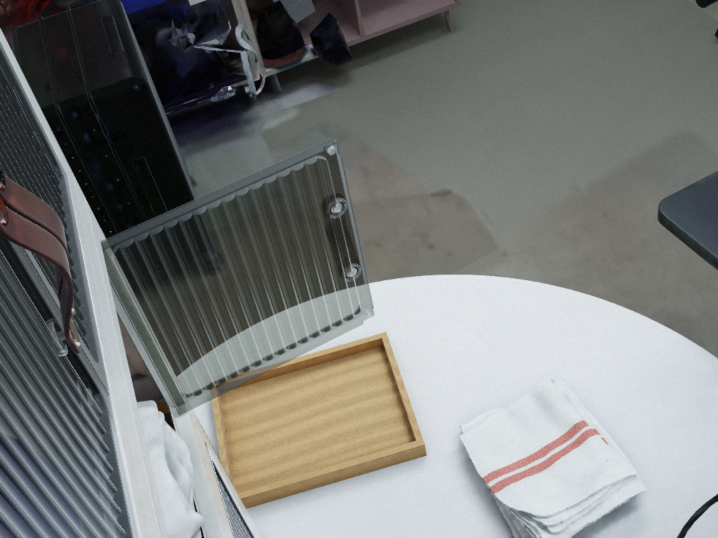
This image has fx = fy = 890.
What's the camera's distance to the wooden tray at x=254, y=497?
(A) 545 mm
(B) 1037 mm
(B)
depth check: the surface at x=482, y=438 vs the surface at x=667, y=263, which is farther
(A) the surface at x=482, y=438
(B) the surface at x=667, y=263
(B)
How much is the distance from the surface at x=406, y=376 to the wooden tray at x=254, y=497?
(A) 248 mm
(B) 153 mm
(A)
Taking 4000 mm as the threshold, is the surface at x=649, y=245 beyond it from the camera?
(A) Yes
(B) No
(B)
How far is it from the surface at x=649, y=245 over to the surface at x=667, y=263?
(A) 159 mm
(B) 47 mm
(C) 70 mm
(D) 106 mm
(C)
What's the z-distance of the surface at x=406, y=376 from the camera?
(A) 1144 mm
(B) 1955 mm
(A)
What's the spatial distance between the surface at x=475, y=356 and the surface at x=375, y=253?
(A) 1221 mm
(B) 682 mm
(A)
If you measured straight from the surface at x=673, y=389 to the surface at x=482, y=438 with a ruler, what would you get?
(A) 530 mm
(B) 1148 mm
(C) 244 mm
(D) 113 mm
(C)
